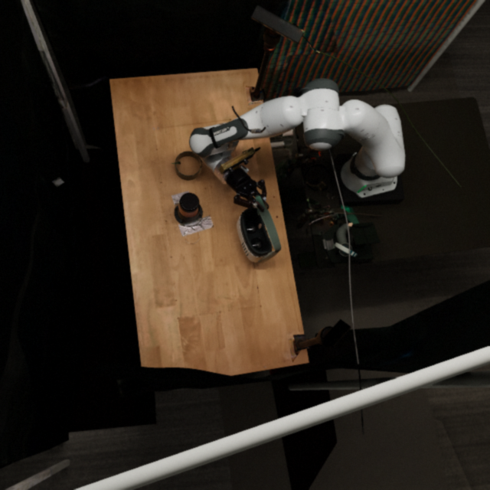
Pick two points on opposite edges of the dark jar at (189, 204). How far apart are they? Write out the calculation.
True size ≈ 6.8 cm
Edges: (179, 203), (198, 206)
Size in pixels = √((198 − 179)² + (206 − 203)²) = 19 px
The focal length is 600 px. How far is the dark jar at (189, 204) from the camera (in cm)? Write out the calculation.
Distance from the camera = focal length × true size ÷ size in pixels = 600 × 6.8 ÷ 19 = 214.7 cm
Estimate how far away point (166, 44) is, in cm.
221.1
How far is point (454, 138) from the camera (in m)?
2.516
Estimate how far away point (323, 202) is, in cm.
237.3
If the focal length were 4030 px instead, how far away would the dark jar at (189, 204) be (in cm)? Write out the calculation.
Distance from the camera = focal length × true size ÷ size in pixels = 4030 × 6.8 ÷ 19 = 1442.3 cm
